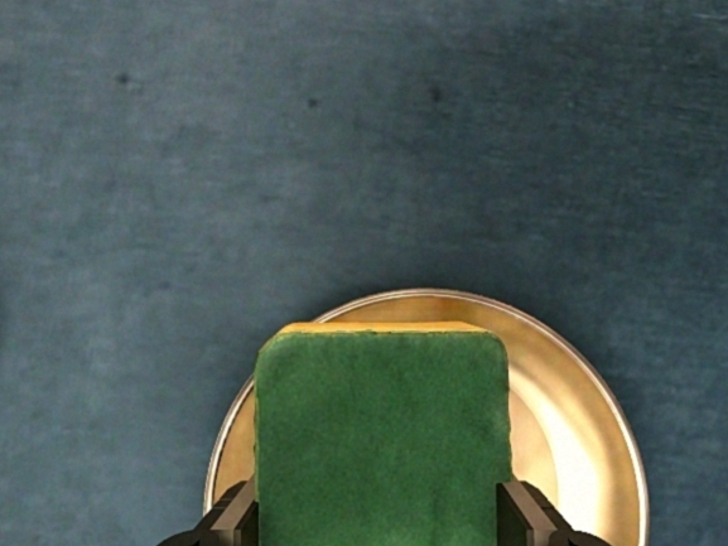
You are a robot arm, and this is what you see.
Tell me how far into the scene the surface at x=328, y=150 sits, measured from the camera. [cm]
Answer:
14.1 cm
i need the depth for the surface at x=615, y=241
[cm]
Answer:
13.2 cm
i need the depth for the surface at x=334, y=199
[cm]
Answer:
13.9 cm
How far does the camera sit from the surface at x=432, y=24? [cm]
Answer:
14.3 cm
